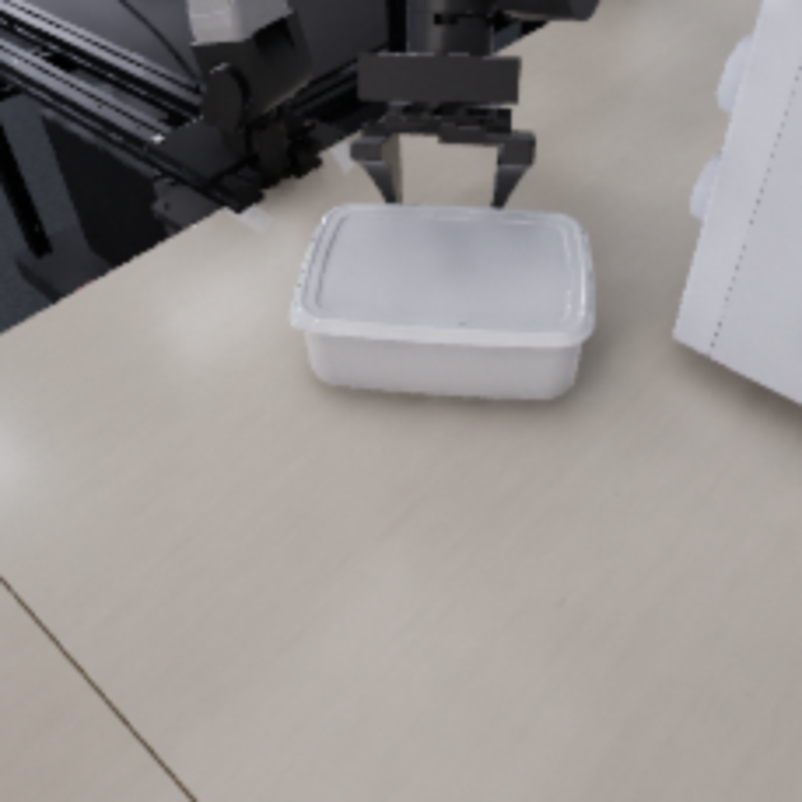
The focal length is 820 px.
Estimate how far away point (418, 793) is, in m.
0.372
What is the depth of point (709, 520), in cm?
47.0
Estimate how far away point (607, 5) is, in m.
1.004
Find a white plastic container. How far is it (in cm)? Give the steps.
Pixel: (513, 369)
Edge pixels: (312, 361), (573, 372)
Size in the image = √((573 - 312)² + (372 - 361)²) = 261 px
Actual size ≈ 16.9 cm
Distance = focal length · actual size / size in the image = 820 · 16.9 / 261 = 53.1 cm
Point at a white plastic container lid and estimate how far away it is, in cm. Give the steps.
Pixel: (425, 295)
Edge pixels: (301, 268), (594, 281)
Size in the image = √((594 - 301)² + (281 - 268)²) = 293 px
Actual size ≈ 19.0 cm
Distance = focal length · actual size / size in the image = 820 · 19.0 / 293 = 53.2 cm
